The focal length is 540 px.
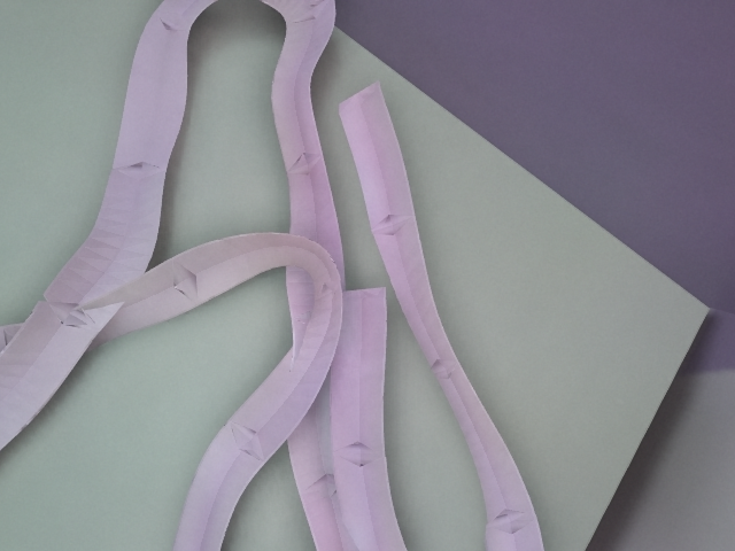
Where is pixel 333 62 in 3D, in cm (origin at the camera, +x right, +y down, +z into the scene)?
(-1.0, -6.3, 15.8)

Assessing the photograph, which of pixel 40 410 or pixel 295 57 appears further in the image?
pixel 295 57

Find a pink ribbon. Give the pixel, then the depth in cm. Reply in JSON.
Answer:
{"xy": [334, 455], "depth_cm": 13.0}

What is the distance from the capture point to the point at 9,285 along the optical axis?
0.131 m

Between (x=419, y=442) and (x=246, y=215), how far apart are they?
76mm

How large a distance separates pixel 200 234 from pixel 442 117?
0.079 metres

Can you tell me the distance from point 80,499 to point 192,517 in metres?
0.026

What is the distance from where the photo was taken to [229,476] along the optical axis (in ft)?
0.409

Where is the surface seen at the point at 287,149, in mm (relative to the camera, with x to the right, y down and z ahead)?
(-21, -34, 144)

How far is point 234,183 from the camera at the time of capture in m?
0.146

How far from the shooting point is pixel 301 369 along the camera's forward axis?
12.9 cm

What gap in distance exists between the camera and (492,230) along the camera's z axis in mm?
156

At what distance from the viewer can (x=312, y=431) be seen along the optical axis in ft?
0.440

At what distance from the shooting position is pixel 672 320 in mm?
161

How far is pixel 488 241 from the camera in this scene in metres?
0.156

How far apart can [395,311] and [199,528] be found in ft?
0.235
